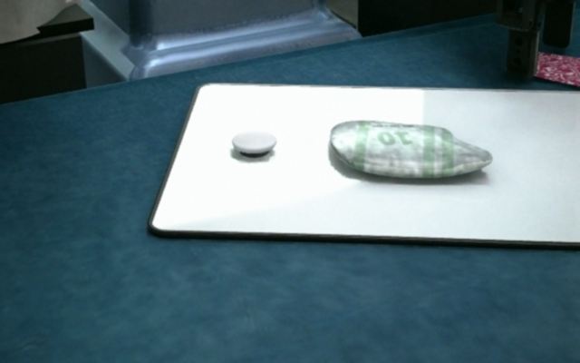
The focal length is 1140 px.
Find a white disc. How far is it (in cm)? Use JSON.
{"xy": [265, 142], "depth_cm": 73.8}
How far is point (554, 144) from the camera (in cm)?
75.6
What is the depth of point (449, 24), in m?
0.984
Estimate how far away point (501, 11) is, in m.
0.817
